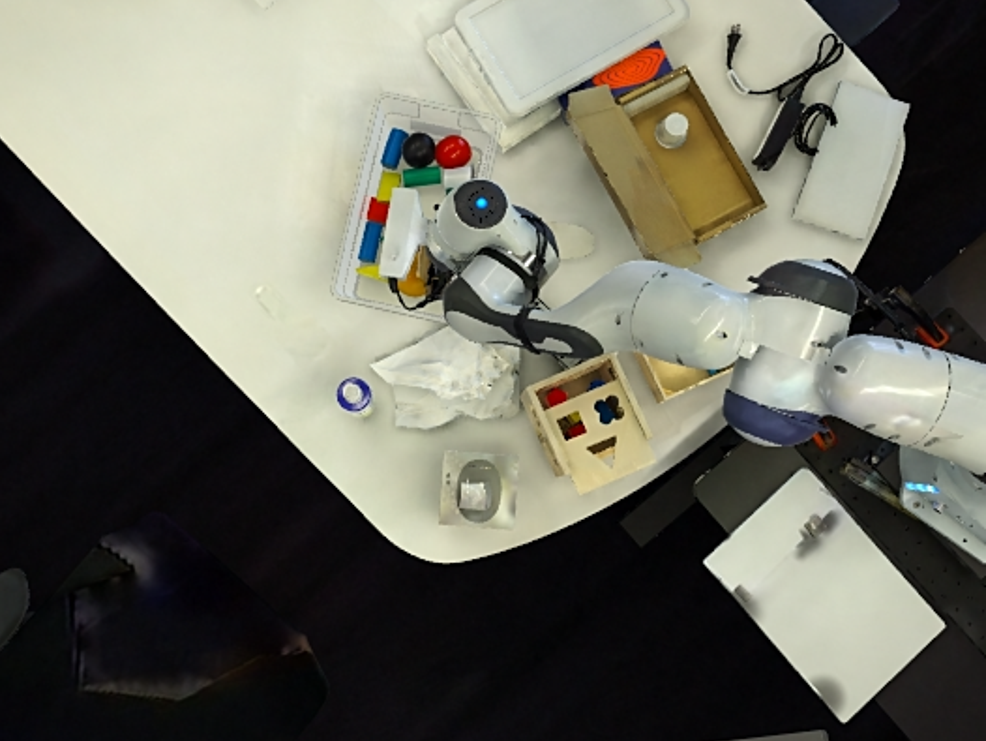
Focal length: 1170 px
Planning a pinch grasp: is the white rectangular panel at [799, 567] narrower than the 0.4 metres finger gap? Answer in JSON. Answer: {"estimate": true}
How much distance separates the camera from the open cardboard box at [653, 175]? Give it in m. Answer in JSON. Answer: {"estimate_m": 1.82}
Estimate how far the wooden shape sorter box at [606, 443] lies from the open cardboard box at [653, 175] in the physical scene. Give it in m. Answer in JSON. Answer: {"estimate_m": 0.42}
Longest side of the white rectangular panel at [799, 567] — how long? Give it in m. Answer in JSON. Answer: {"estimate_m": 0.29}
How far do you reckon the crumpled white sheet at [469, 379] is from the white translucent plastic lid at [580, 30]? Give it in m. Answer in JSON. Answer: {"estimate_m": 0.59}
